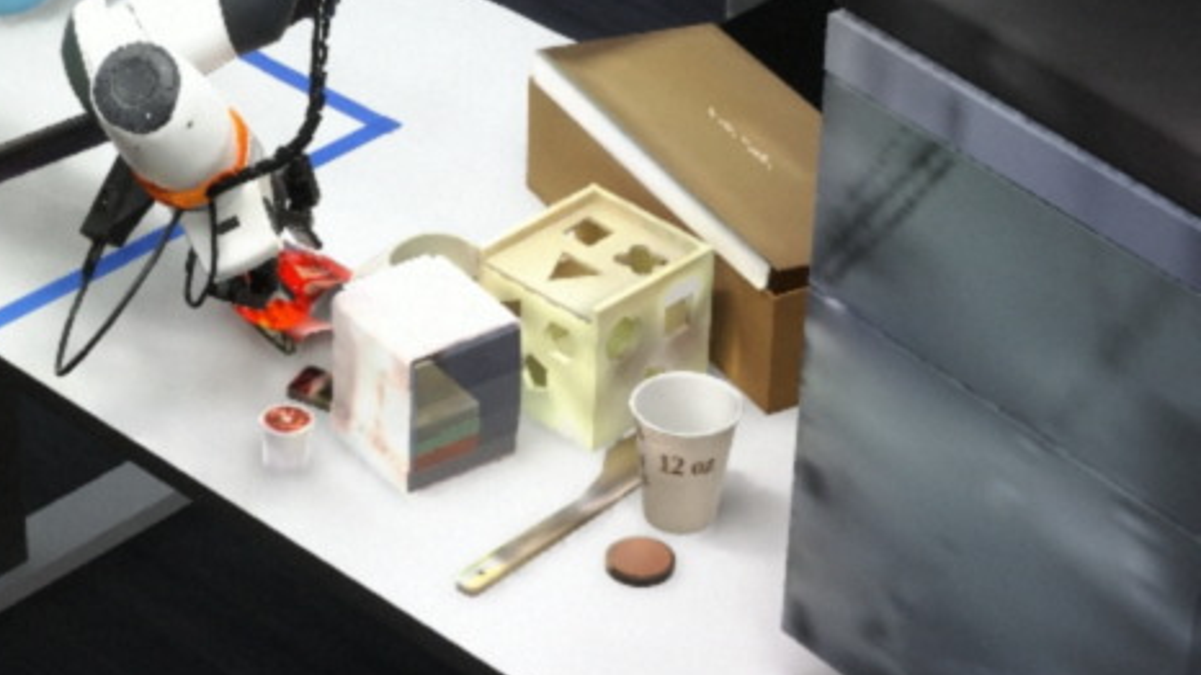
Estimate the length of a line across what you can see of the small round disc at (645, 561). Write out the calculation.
Actual span ≈ 5.4 cm
Endpoints: (606, 561), (674, 561)
Span in the image = 674 - 606 = 68 px
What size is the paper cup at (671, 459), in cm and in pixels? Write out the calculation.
Actual span ≈ 12.9 cm
Endpoints: (653, 527), (695, 373)
Span in the image = sqrt((695 - 653)^2 + (527 - 373)^2) = 160 px
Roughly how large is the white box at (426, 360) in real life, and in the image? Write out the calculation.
Actual span ≈ 19.7 cm
Endpoints: (426, 255), (426, 489)
Span in the image = 489 - 255 = 234 px
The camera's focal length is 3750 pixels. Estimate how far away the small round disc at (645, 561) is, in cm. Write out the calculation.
Depth = focal length * actual span / span in the image = 3750 * 5.4 / 68 = 297.8 cm
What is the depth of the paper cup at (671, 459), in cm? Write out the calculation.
Depth = focal length * actual span / span in the image = 3750 * 12.9 / 160 = 302.3 cm
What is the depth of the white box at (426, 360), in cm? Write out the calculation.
Depth = focal length * actual span / span in the image = 3750 * 19.7 / 234 = 315.7 cm
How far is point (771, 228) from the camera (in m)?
3.156
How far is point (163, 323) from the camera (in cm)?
329.2
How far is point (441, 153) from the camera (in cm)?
353.4
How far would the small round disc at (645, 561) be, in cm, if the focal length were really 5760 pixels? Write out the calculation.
Depth = focal length * actual span / span in the image = 5760 * 5.4 / 68 = 457.4 cm
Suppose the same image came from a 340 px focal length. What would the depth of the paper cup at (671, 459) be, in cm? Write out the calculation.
Depth = focal length * actual span / span in the image = 340 * 12.9 / 160 = 27.4 cm
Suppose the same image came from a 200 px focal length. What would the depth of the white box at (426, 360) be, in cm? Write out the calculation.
Depth = focal length * actual span / span in the image = 200 * 19.7 / 234 = 16.8 cm
